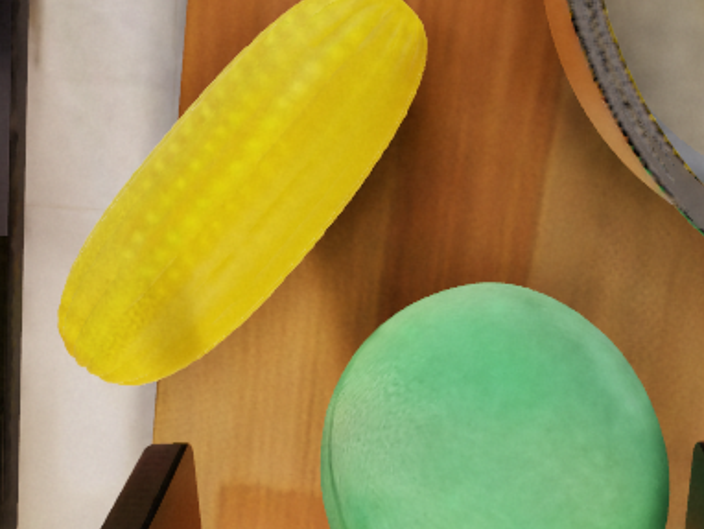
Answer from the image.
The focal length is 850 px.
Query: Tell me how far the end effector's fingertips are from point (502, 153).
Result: 6.0 centimeters
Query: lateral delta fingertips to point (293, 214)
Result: left: 2.6 centimeters
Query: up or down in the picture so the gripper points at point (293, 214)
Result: up
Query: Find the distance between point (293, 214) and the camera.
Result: 14.8 centimeters
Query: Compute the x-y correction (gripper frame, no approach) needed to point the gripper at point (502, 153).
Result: right: 1.3 centimeters / up: 4.6 centimeters
